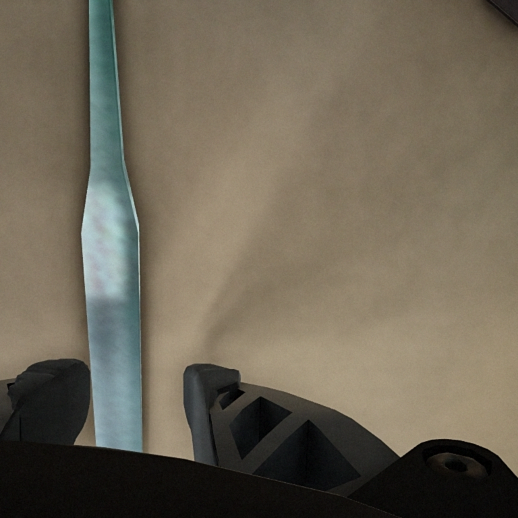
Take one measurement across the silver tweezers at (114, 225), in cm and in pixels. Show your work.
True size ≈ 1.0 cm
Edge pixels: (82, 227), (138, 225)
Size in pixels = √((138 - 82)² + (227 - 225)²) = 56 px
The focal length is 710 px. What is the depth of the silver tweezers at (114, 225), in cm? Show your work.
Distance = focal length · true size / size in pixels = 710 · 1.0 / 56 = 12.7 cm
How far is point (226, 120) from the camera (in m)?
0.121
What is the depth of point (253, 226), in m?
0.129
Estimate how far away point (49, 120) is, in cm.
12.1
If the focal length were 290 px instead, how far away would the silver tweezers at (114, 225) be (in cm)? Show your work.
Distance = focal length · true size / size in pixels = 290 · 1.0 / 56 = 5.2 cm
